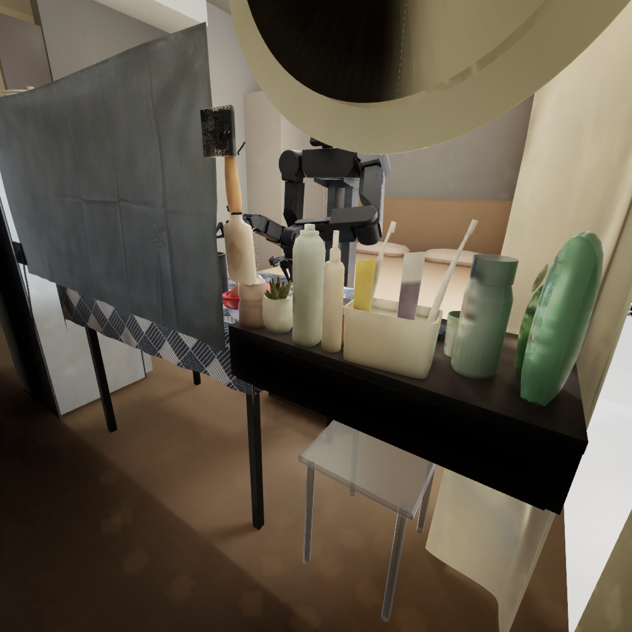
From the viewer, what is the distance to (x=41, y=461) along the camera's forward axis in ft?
4.736

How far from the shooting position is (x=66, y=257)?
3.768 ft

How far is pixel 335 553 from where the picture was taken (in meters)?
1.108

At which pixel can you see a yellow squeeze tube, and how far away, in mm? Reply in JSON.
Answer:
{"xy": [365, 296], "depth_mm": 603}

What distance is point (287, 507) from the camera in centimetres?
126.6

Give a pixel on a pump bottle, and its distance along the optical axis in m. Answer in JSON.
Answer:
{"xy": [334, 308], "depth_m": 0.625}

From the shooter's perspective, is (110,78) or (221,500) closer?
(110,78)

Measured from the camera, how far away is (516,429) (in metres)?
0.481

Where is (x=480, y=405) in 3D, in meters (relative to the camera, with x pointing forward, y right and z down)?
(0.506, 0.247, 0.134)

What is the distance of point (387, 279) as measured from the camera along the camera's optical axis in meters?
2.754

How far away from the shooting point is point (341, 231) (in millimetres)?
1204

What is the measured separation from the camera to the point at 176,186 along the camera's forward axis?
0.755m

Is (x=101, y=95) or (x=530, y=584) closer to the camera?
(x=101, y=95)

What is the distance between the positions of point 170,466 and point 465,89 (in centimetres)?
158.9

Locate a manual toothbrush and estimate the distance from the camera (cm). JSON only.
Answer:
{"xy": [431, 316], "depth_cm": 58.0}

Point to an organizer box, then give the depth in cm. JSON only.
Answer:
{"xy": [411, 343], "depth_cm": 55.5}

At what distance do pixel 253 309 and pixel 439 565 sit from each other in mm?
1028

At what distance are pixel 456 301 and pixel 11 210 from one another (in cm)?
231.2

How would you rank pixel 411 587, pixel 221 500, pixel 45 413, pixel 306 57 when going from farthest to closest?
pixel 45 413, pixel 221 500, pixel 411 587, pixel 306 57

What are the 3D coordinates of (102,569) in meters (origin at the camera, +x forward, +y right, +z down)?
(1.043, -0.660, 0.782)

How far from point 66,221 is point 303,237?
919mm
